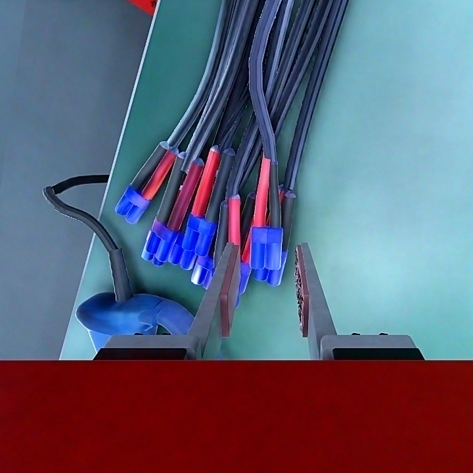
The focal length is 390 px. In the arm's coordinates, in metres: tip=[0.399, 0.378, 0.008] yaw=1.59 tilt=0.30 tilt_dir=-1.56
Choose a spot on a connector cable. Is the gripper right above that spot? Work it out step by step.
Connector cable: pixel (273, 234)
Spot straight below the gripper: (281, 243)
Gap right in the picture ~ -0.004 m
Gap up in the picture ~ 0.006 m
Picture right, in the arm's axes = (cos(yaw), sin(yaw)) = (cos(1.59), sin(1.59)) = (-0.019, 1.000)
Picture up, in the arm's axes = (-sin(yaw), cos(yaw)) = (-1.000, -0.019)
Move = gap right * picture right + gap up * picture up = -0.004 * (-0.019, 1.000) + 0.006 * (-1.000, -0.019) = (-0.006, -0.004) m
New position = tip + move = (0.399, 0.378) + (-0.006, -0.004) = (0.393, 0.374) m
Distance to move = sqrt((-0.006)**2 + (-0.004)**2) = 0.007 m
Lined up (within 0.02 m)? 0.007 < 0.02, so yes
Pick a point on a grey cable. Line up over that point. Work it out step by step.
Grey cable: pixel (261, 108)
Spot straight below the gripper: (281, 243)
Gap right in the picture ~ -0.012 m
Gap up in the picture ~ 0.074 m
Picture right, in the arm's axes = (cos(yaw), sin(yaw)) = (cos(1.59), sin(1.59)) = (-0.019, 1.000)
Picture up, in the arm's axes = (-sin(yaw), cos(yaw)) = (-1.000, -0.019)
Move = gap right * picture right + gap up * picture up = -0.012 * (-0.019, 1.000) + 0.074 * (-1.000, -0.019) = (-0.074, -0.013) m
New position = tip + move = (0.399, 0.378) + (-0.074, -0.013) = (0.325, 0.365) m
Distance to move = sqrt((-0.074)**2 + (-0.013)**2) = 0.075 m
Lined up to begin with (within 0.02 m)? 0.075 >= 0.02, so no
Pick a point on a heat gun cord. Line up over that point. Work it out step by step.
Heat gun cord: pixel (49, 192)
Spot straight below the gripper: (281, 243)
Gap right in the picture ~ -0.170 m
Gap up in the picture ~ 0.017 m
Picture right, in the arm's axes = (cos(yaw), sin(yaw)) = (cos(1.59), sin(1.59)) = (-0.019, 1.000)
Picture up, in the arm's axes = (-sin(yaw), cos(yaw)) = (-1.000, -0.019)
Move = gap right * picture right + gap up * picture up = -0.170 * (-0.019, 1.000) + 0.017 * (-1.000, -0.019) = (-0.014, -0.170) m
New position = tip + move = (0.399, 0.378) + (-0.014, -0.170) = (0.385, 0.208) m
Distance to move = sqrt((-0.014)**2 + (-0.170)**2) = 0.171 m
Lined up to begin with (within 0.02 m)? 0.171 >= 0.02, so no
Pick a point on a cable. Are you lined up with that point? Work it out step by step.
Cable: pixel (205, 85)
Spot straight below the gripper: (281, 243)
Gap right in the picture ~ -0.048 m
Gap up in the picture ~ 0.086 m
Picture right, in the arm's axes = (cos(yaw), sin(yaw)) = (cos(1.59), sin(1.59)) = (-0.019, 1.000)
Picture up, in the arm's axes = (-sin(yaw), cos(yaw)) = (-1.000, -0.019)
Move = gap right * picture right + gap up * picture up = -0.048 * (-0.019, 1.000) + 0.086 * (-1.000, -0.019) = (-0.085, -0.050) m
New position = tip + move = (0.399, 0.378) + (-0.085, -0.050) = (0.314, 0.328) m
Distance to move = sqrt((-0.085)**2 + (-0.050)**2) = 0.099 m
Lined up (within 0.02 m)? 0.099 >= 0.02, so no
